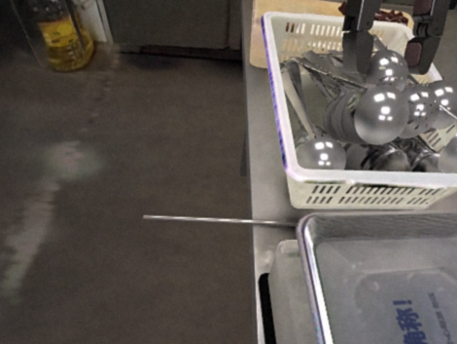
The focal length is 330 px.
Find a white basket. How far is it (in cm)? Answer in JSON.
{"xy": [296, 173], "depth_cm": 42.4}
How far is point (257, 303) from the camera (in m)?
0.45
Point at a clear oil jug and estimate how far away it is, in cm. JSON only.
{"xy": [45, 16], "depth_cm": 159.2}
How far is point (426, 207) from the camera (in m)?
0.56
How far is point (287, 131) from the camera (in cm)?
46.6
